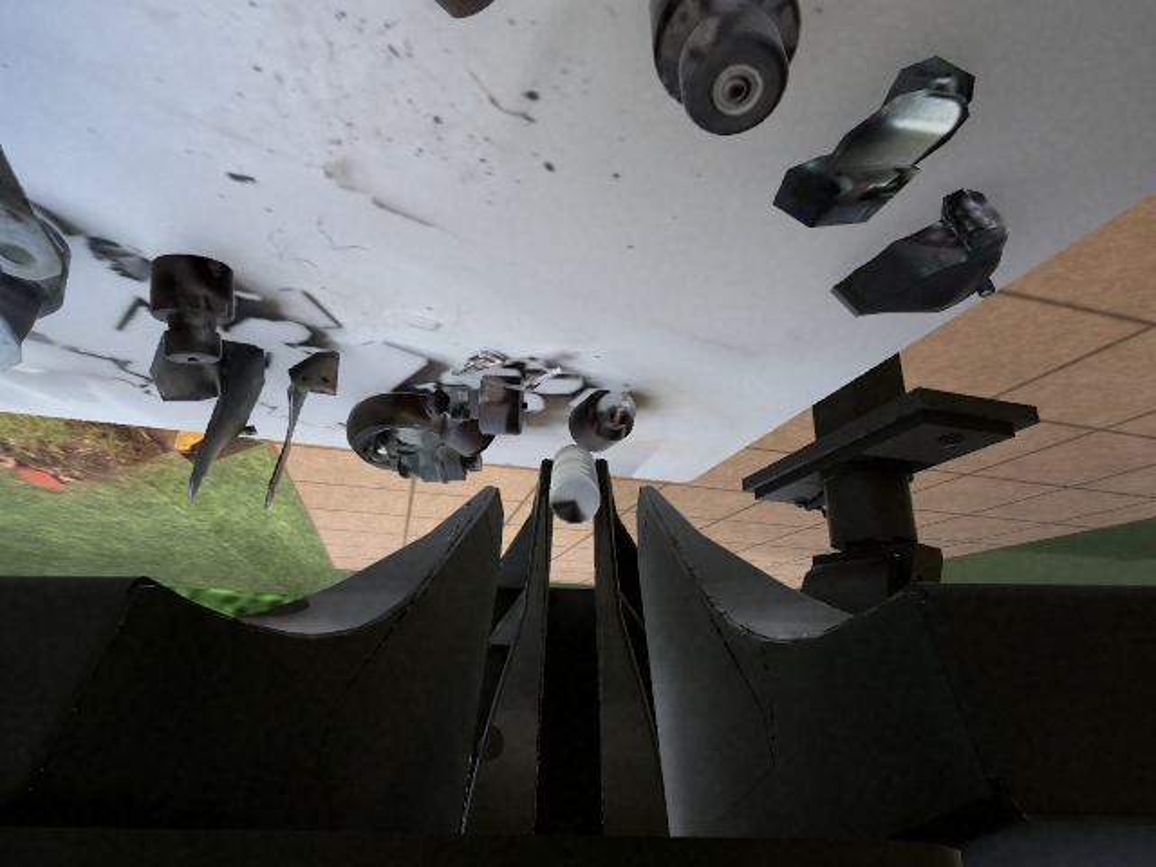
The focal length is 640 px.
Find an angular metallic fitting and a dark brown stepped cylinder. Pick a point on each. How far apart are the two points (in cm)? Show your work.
Angular metallic fitting: pixel (871, 176), depth: about 20.2 cm
Dark brown stepped cylinder: pixel (201, 302), depth: about 28.3 cm
Gap in the image plane: about 26.0 cm
Depth gap = 28.3 - 20.2 = 8.1 cm
Distance = sqrt(gap in the image plane^2 + depth gap^2) = sqrt(26.0^2 + 8.1^2) = 27.2 cm
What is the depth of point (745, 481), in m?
0.611
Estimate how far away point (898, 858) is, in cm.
2.5
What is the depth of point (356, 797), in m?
0.064
